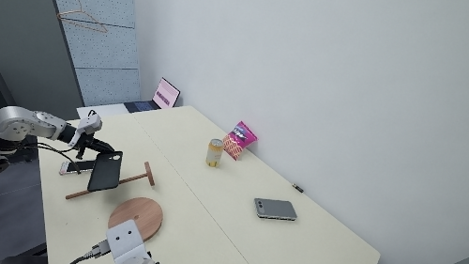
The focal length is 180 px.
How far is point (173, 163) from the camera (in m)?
0.74
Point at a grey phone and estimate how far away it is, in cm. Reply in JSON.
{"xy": [260, 205], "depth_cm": 62.9}
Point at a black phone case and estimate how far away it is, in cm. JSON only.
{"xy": [98, 177], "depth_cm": 50.0}
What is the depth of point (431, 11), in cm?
39.2
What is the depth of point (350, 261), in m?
0.55
